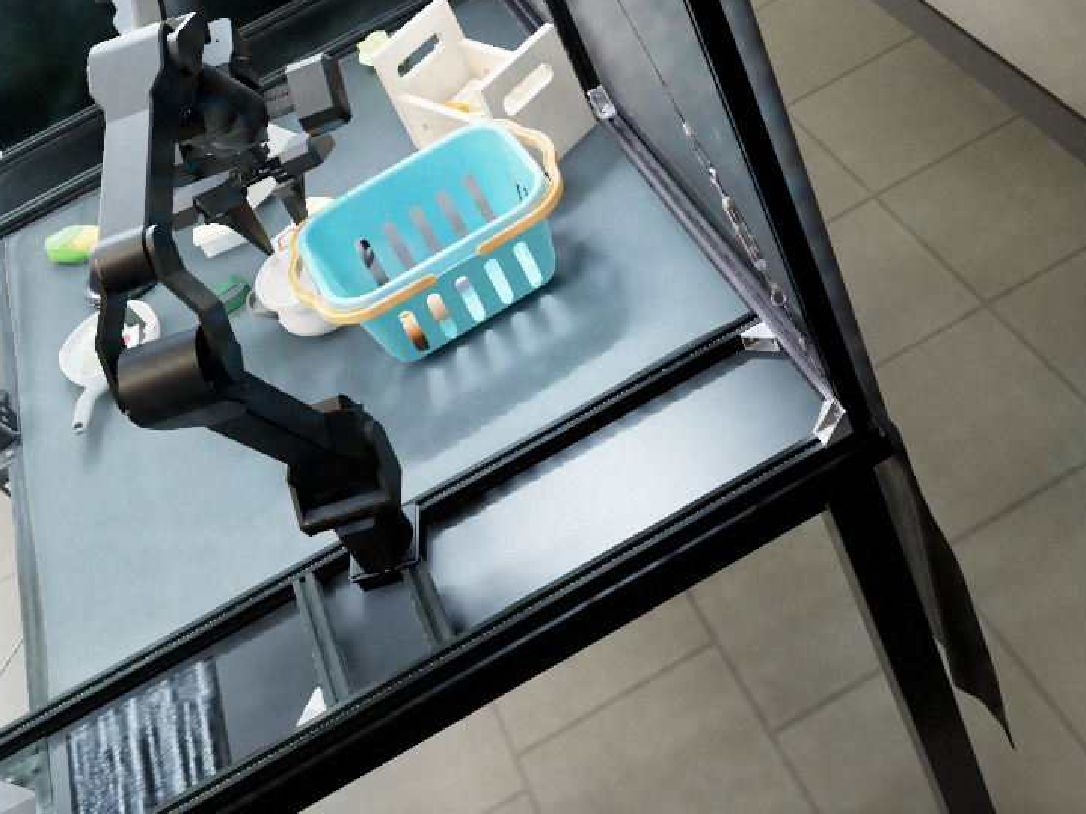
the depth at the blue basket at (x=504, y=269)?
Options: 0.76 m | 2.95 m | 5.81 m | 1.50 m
1.50 m
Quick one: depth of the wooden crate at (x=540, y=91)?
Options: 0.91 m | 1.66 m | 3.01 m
1.66 m
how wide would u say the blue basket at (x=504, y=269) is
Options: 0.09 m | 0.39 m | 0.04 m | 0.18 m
0.18 m
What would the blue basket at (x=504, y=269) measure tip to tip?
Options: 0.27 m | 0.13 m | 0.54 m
0.27 m
